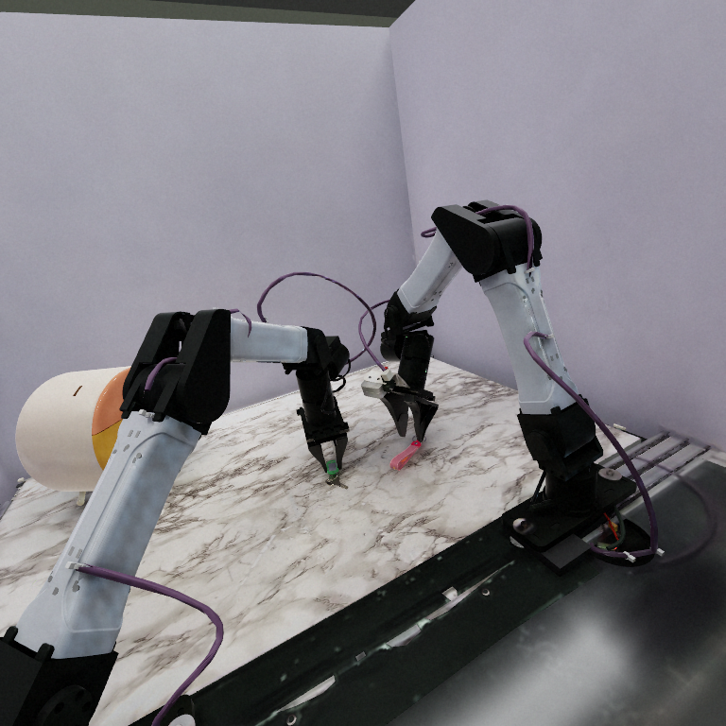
I'm trying to figure out if the surface at (x=499, y=289) or the surface at (x=453, y=492) is closer to the camera. Which?
surface at (x=499, y=289)

The surface at (x=166, y=282) closer than the surface at (x=654, y=620)? Yes or no?
No.

Find the depth of the surface at (x=627, y=364). Use centimetres. Leave out the unit.
72.8

Tell me how far into the scene the surface at (x=388, y=466) sits, measured from the camera. Use centimetres. Leave out the unit.
72.3

Checking: how far is the surface at (x=267, y=509) from my camera right now? Use centimetres. Leave out the unit.
66.3

